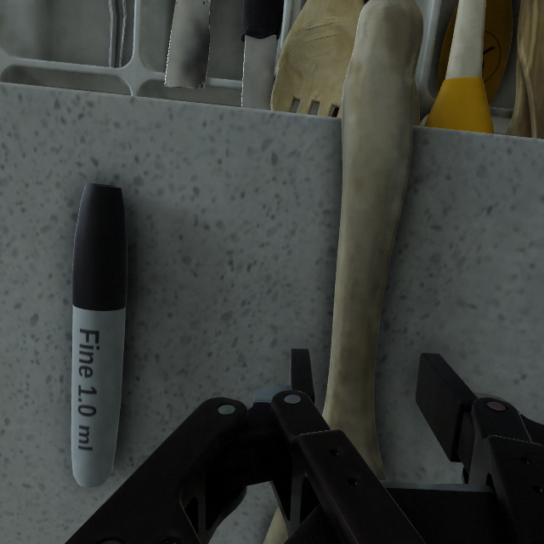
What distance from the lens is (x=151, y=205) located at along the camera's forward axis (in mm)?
183

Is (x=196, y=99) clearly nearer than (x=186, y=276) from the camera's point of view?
No

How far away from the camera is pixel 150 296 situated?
0.627 ft

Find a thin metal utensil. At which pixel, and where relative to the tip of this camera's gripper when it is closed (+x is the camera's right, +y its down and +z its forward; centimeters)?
(115, 47), offset (-15.1, -20.5, 13.9)

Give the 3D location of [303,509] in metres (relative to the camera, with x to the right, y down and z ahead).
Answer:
(0.007, 0.054, 0.095)

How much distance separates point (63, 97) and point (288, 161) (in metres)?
0.10

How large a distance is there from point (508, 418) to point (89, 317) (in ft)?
0.51

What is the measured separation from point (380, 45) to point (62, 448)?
23.4 centimetres

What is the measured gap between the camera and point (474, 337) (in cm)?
18.9

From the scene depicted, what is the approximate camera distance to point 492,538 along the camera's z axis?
7.7 centimetres

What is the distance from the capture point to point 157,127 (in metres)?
0.18

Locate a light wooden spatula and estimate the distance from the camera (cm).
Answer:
(374, 108), 16.3 cm

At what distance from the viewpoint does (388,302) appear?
18.8 centimetres

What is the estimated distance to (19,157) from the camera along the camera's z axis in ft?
0.59

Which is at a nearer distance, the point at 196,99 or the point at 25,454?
the point at 25,454

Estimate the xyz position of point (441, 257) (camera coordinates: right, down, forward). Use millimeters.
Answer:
(74, -7, 183)

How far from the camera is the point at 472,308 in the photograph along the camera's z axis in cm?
18.7

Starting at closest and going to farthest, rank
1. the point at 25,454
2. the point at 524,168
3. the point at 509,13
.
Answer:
the point at 524,168, the point at 25,454, the point at 509,13

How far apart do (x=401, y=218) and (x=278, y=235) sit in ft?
0.18

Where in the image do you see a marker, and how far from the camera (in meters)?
(93, 421), 0.184 meters

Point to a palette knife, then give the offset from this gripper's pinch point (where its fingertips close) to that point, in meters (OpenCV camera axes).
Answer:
(189, 54), offset (-0.089, -0.183, 0.107)
